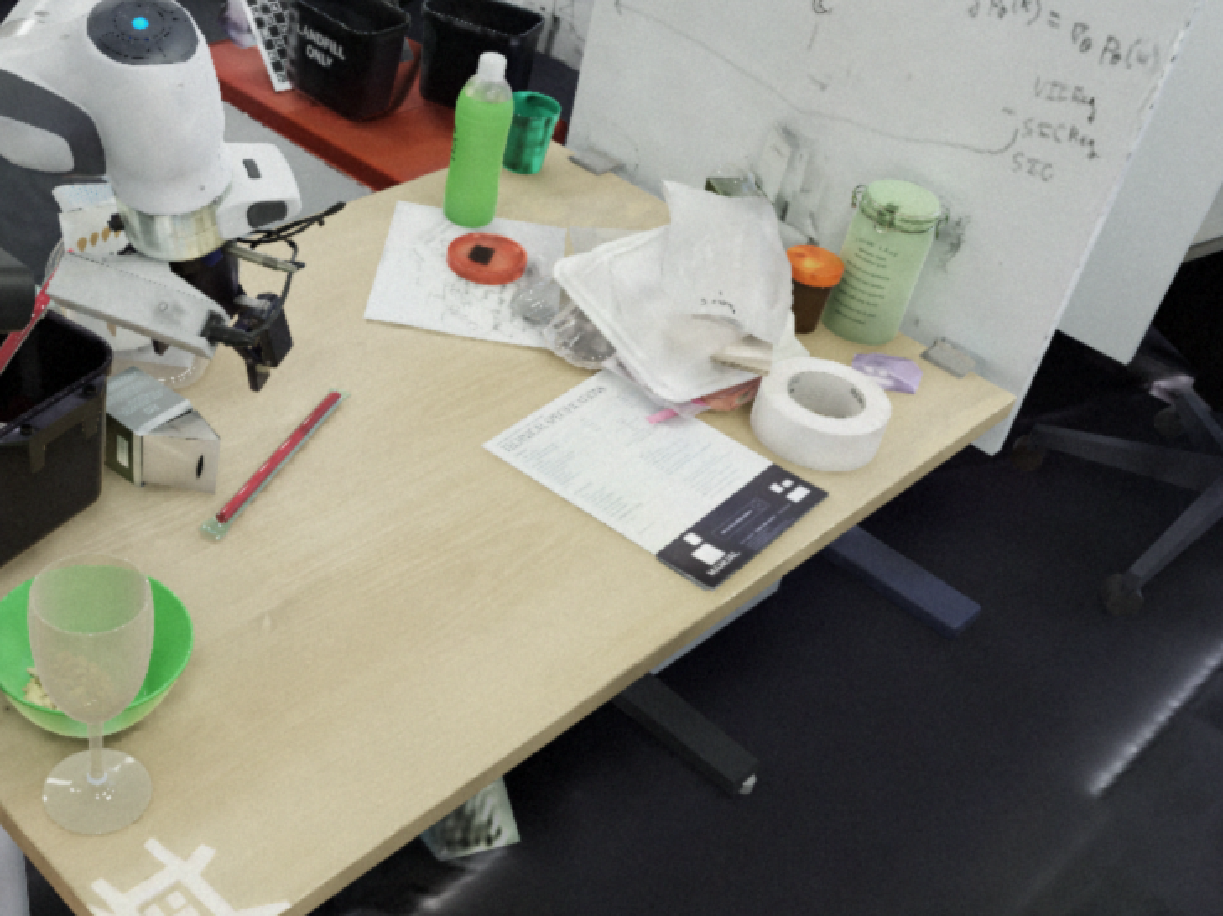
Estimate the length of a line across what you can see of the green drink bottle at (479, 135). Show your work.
Physical span ≈ 18.2 cm
Edge pixels: (465, 227), (489, 80)
Span in the image = sqrt((489 - 465)^2 + (227 - 80)^2) = 149 px
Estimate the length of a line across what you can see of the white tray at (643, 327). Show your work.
Physical span ≈ 20.4 cm
Edge pixels: (604, 243), (715, 392)
Span in the image = sqrt((715 - 604)^2 + (392 - 243)^2) = 186 px
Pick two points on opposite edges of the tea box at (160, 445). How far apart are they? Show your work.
Physical span ≈ 9.2 cm
Edge pixels: (157, 482), (166, 385)
Span in the image = sqrt((166 - 157)^2 + (482 - 385)^2) = 97 px
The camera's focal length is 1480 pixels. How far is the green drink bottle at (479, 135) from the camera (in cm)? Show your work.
Depth = focal length * physical span / span in the image = 1480 * 18.2 / 149 = 180.8 cm
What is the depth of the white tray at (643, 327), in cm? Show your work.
Depth = focal length * physical span / span in the image = 1480 * 20.4 / 186 = 162.3 cm
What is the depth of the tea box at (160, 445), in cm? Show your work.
Depth = focal length * physical span / span in the image = 1480 * 9.2 / 97 = 140.4 cm
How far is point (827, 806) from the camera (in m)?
2.138
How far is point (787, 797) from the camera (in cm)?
214.1
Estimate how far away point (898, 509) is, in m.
2.701
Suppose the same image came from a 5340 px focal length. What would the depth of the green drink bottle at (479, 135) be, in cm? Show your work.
Depth = focal length * physical span / span in the image = 5340 * 18.2 / 149 = 652.3 cm
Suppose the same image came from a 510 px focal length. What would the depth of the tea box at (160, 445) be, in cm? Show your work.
Depth = focal length * physical span / span in the image = 510 * 9.2 / 97 = 48.4 cm
